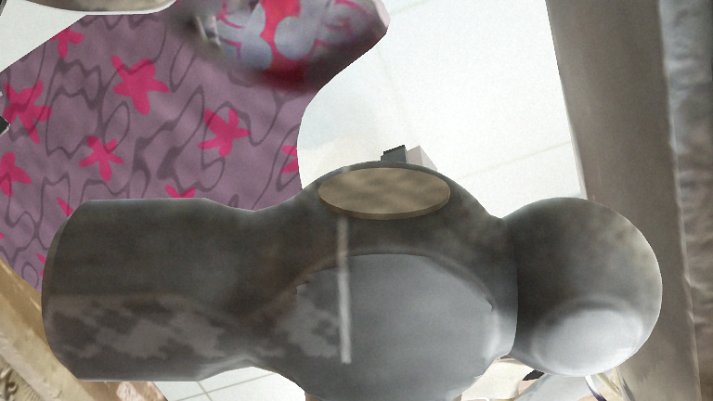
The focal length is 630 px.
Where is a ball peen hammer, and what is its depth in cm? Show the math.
Pixel: (168, 299)
Edges: (42, 280), (661, 280)
Span in pixels = 661 - 42 = 619 px
Actual span ≈ 6.3 cm
Depth = focal length * actual span / span in pixels = 630 * 6.3 / 619 = 6.4 cm
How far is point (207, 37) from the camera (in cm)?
47.5
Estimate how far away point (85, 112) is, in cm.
51.4
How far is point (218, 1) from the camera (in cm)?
46.8
